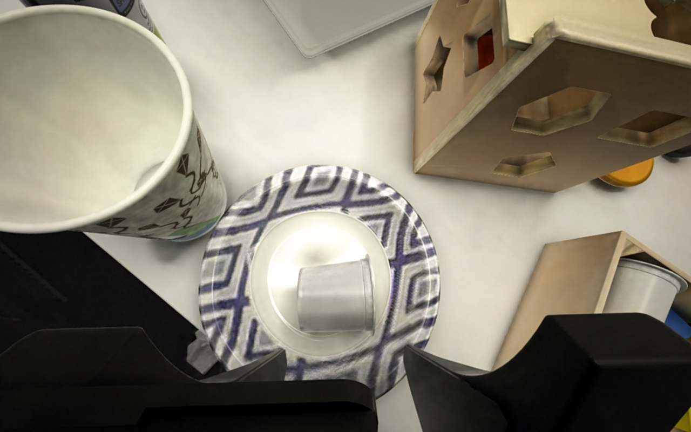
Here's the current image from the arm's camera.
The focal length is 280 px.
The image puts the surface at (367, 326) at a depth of 17 centimeters.
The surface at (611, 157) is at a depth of 19 centimeters.
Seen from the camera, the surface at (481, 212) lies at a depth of 25 centimeters.
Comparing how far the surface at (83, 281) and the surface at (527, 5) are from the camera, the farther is the surface at (83, 281).
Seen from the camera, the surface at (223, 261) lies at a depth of 17 centimeters.
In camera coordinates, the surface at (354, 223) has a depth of 22 centimeters.
